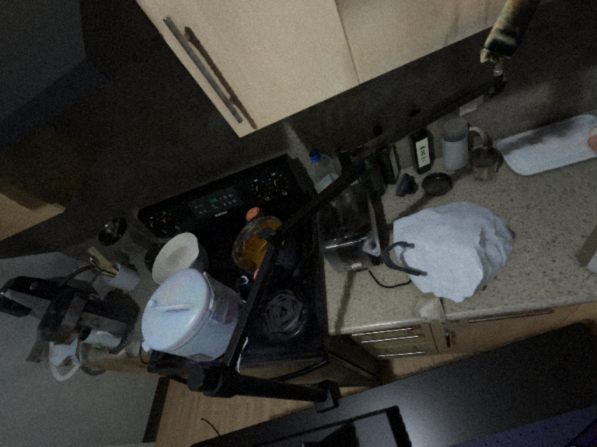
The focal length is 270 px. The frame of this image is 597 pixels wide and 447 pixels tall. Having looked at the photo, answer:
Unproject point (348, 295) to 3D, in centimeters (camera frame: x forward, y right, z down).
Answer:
(93.4, 17.4, 24.9)

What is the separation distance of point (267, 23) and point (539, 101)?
94.3cm

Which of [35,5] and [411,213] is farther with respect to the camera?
[411,213]

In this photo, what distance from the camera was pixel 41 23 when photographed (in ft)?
1.332

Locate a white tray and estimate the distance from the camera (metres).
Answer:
[574,145], 0.857 metres

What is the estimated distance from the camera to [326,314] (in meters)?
0.913

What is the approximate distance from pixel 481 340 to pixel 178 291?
120.0cm

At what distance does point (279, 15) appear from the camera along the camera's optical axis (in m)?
0.453

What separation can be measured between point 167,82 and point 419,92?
31.28 inches

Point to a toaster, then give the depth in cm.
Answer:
[343, 240], 85.0 cm

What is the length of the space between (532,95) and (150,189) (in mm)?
1489

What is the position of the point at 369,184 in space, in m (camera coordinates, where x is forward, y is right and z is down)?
(1.030, 0.272, -0.150)

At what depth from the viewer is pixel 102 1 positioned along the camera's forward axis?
15.68 inches

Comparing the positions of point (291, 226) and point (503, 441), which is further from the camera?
point (503, 441)

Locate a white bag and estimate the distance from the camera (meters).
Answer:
[424, 238], 0.752 meters

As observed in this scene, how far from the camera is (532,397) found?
2.033ft

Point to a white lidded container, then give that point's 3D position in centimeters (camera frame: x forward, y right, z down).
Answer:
(190,296), at (82.8, -33.1, 22.6)

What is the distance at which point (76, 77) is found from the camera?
410mm

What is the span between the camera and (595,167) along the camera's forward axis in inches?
31.96

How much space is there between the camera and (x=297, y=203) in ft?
3.788

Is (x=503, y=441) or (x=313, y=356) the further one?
(x=313, y=356)
